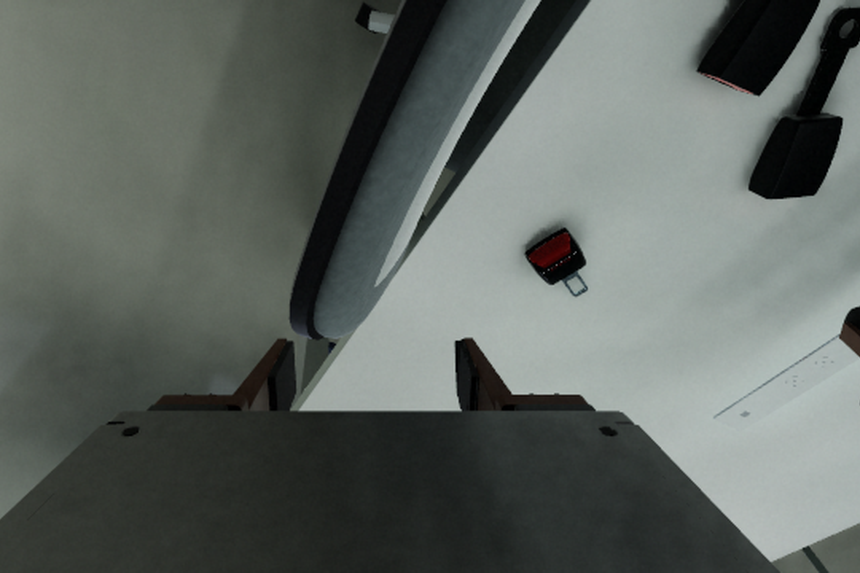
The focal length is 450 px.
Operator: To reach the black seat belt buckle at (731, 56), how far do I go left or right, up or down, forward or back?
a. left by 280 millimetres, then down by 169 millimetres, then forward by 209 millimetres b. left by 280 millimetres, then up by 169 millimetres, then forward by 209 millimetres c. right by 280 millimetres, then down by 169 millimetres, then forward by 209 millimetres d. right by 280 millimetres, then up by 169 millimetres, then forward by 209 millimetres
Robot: d
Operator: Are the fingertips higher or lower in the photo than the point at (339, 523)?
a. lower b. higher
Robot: b
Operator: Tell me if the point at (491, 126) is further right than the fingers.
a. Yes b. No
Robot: a
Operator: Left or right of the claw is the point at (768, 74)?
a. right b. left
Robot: a
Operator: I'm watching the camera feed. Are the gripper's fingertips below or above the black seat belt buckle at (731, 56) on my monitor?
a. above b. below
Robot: b
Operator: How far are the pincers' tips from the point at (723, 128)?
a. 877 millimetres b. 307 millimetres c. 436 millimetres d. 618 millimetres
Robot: c
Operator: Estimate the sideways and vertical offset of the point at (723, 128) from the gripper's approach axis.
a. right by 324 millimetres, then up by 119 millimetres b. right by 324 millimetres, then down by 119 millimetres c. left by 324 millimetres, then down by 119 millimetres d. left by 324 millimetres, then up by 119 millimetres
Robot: a
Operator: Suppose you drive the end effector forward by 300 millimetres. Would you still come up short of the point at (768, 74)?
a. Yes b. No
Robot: b
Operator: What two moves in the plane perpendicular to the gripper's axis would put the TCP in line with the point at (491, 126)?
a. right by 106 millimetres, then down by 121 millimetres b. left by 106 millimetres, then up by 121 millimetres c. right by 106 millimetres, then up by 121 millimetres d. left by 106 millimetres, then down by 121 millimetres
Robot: c
